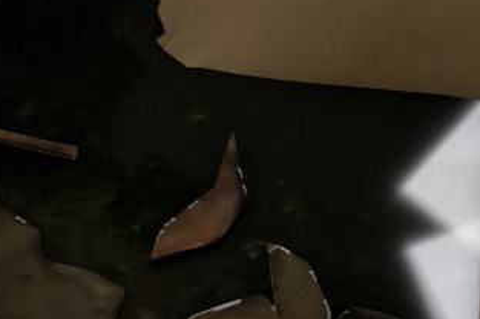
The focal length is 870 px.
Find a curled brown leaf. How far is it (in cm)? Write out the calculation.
Location: (209, 226)
Edges: (197, 199), (231, 224)
Apparent span = sqrt((231 - 197)^2 + (224 - 199)^2) = 42 px
True span ≈ 1.4 cm
Distance from the camera = focal length * true span / apparent span = 870 * 1.4 / 42 = 29.0 cm
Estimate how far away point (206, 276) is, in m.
0.29
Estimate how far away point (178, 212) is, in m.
0.30
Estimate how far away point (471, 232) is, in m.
0.30
